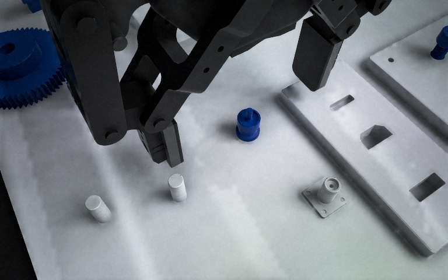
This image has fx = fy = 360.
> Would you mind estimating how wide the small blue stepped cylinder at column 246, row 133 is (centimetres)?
1.3 cm.
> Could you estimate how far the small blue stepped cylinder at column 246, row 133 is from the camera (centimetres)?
20.2 cm.
